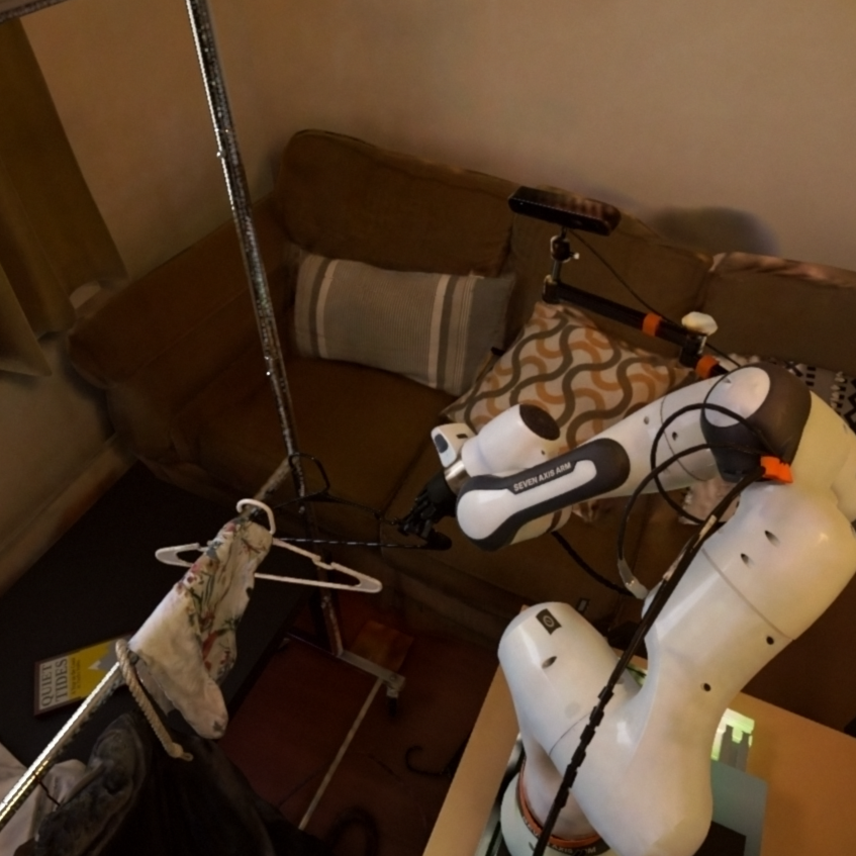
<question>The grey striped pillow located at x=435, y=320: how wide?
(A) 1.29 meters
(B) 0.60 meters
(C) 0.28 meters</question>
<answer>C</answer>
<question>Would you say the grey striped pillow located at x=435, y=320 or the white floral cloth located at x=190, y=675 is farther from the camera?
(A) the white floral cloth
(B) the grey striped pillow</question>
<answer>B</answer>
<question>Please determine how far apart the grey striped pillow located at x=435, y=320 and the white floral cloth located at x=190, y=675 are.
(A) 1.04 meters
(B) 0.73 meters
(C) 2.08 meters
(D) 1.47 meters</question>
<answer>A</answer>
